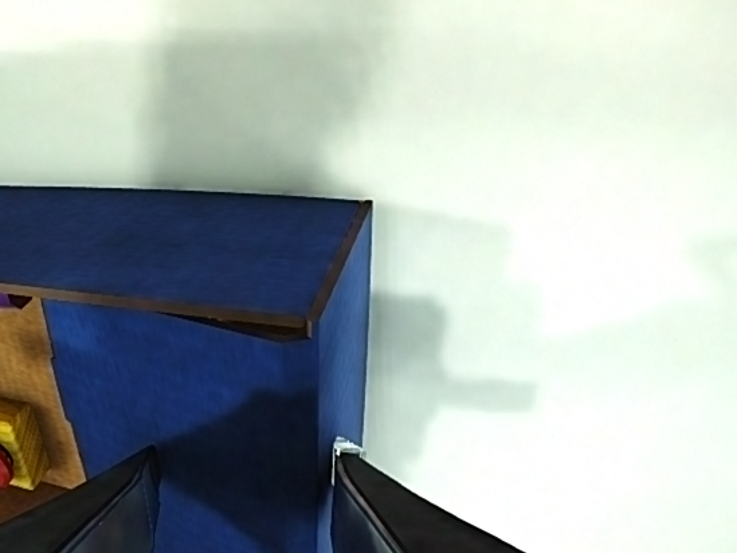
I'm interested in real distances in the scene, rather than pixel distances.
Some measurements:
The spot at pixel (244, 436) and the spot at pixel (612, 546) sit about 6.7 in from each other.
Seen from the camera, the spot at pixel (604, 534) lies at a depth of 8.8 in.
Of the spot at pixel (244, 436) and the spot at pixel (612, 546), the camera is closer to the spot at pixel (244, 436).
Depth-wise, of the spot at pixel (669, 512) and the spot at pixel (167, 498), the nearer is the spot at pixel (167, 498).
The 3D distance between the spot at pixel (669, 512) and the spot at pixel (167, 498) comes to 7.1 in.
